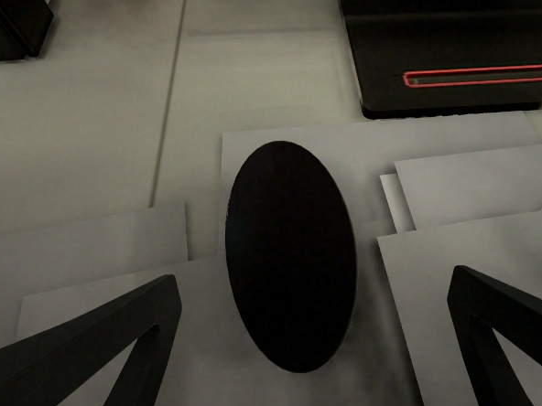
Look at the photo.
Q: Kindly provide the distance between the black mouse seen at column 296, row 203 and the white paper seen at column 488, row 192. (in meters)
A: 0.112
Q: Quick check: the black mouse seen at column 296, row 203 wider than 0.1 meters?
A: No
Q: Looking at this photo, what's the depth of the white paper seen at column 488, row 192, in meters?
A: 0.191
Q: Range to the black mouse seen at column 296, row 203, in meters?
A: 0.157
